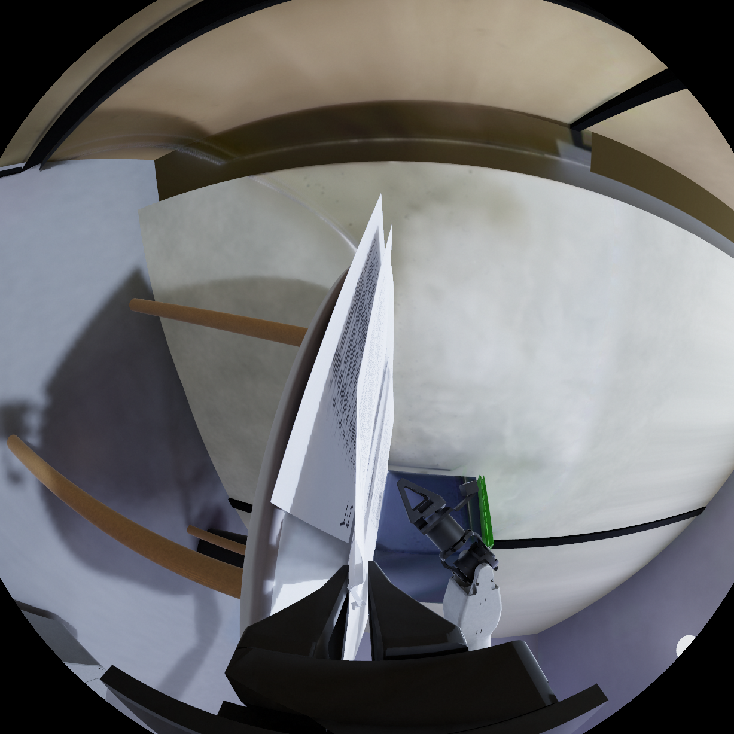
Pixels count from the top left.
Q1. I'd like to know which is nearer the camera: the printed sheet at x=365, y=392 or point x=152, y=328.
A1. The printed sheet at x=365, y=392

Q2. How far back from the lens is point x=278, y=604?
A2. 0.109 m

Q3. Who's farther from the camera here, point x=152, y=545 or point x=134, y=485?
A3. Point x=134, y=485

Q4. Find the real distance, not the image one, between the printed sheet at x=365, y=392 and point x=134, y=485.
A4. 0.905 m

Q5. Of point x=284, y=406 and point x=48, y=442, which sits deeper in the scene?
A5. Point x=48, y=442

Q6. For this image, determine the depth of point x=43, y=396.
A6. 0.367 m

